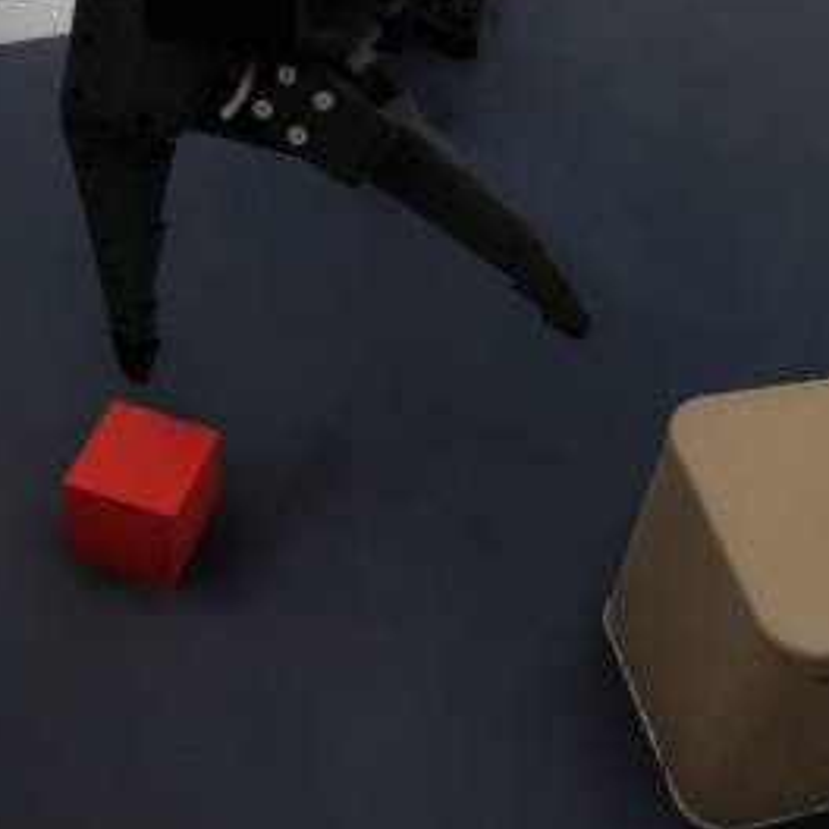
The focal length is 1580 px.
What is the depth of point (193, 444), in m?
0.404
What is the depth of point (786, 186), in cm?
57.7
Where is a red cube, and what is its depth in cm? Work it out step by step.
Pixel: (152, 500)
Edge pixels: (116, 567), (164, 414)
Span in pixels = √((164 − 116)² + (567 − 414)²) = 160 px
Actual span ≈ 4.1 cm
Depth = focal length × actual span / span in pixels = 1580 × 4.1 / 160 = 40.5 cm
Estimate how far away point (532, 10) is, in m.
0.627
